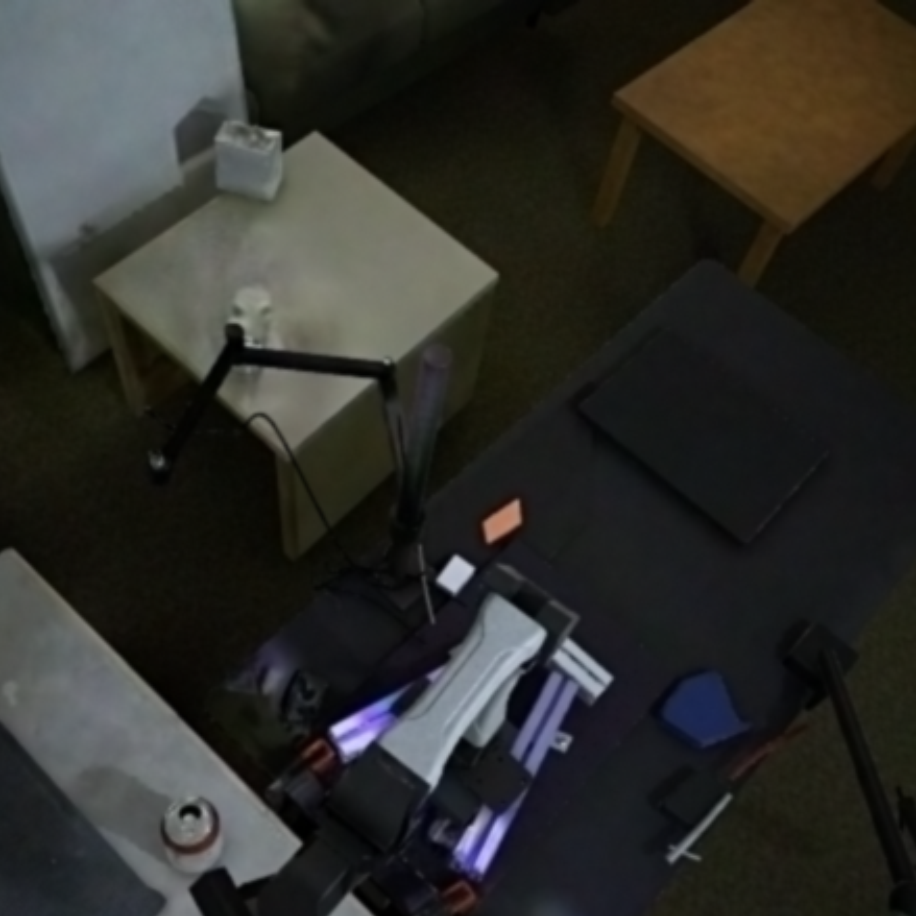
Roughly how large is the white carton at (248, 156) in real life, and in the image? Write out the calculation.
Actual size ≈ 14.7 cm
Edges: (240, 194), (255, 125)
Apparent size = sqrt((255 - 240)^2 + (194 - 125)^2) = 71 px
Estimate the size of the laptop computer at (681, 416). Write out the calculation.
Actual size ≈ 33.7 cm
Edges: (622, 368), (784, 500)
Apparent size = sqrt((784 - 622)^2 + (500 - 368)^2) = 209 px
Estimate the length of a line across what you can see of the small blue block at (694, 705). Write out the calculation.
Actual size ≈ 9.0 cm
Edges: (680, 684), (717, 740)
Apparent size = sqrt((717 - 680)^2 + (740 - 684)^2) = 67 px
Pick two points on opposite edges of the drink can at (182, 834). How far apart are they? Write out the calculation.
Actual size ≈ 6.7 cm
Edges: (160, 834), (221, 834)
Apparent size = 221 - 160 = 61 px
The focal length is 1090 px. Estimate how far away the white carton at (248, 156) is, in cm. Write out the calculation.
Distance = focal length * actual size / apparent size = 1090 * 14.7 / 71 = 225.7 cm
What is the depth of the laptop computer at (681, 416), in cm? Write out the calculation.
Distance = focal length * actual size / apparent size = 1090 * 33.7 / 209 = 175.8 cm
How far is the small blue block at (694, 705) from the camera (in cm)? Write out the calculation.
Distance = focal length * actual size / apparent size = 1090 * 9.0 / 67 = 146.4 cm
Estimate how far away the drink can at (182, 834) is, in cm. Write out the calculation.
Distance = focal length * actual size / apparent size = 1090 * 6.7 / 61 = 119.7 cm
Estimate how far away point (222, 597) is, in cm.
231.4
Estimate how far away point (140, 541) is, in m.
2.35
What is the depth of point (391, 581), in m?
1.57
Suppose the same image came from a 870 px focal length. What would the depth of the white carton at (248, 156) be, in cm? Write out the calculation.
Distance = focal length * actual size / apparent size = 870 * 14.7 / 71 = 180.1 cm
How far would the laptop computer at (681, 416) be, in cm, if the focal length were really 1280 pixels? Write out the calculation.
Distance = focal length * actual size / apparent size = 1280 * 33.7 / 209 = 206.4 cm
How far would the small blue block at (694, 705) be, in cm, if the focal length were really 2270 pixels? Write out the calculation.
Distance = focal length * actual size / apparent size = 2270 * 9.0 / 67 = 304.9 cm
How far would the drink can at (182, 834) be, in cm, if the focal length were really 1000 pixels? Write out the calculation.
Distance = focal length * actual size / apparent size = 1000 * 6.7 / 61 = 109.8 cm
